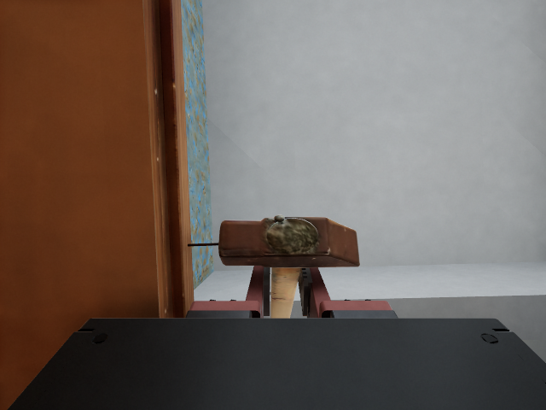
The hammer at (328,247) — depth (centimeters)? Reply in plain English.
The camera sees the hammer at (328,247) at a depth of 14.8 centimeters.
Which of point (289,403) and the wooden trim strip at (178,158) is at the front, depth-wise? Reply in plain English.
Measured from the camera, the closer of point (289,403) and the wooden trim strip at (178,158) is point (289,403).
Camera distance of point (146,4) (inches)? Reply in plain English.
The depth of point (146,4) is 5.4 inches.
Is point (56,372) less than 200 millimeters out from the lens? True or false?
True.
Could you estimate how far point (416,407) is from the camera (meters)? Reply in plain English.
The camera is separated from point (416,407) by 0.078 meters.
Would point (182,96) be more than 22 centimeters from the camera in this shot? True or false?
False.
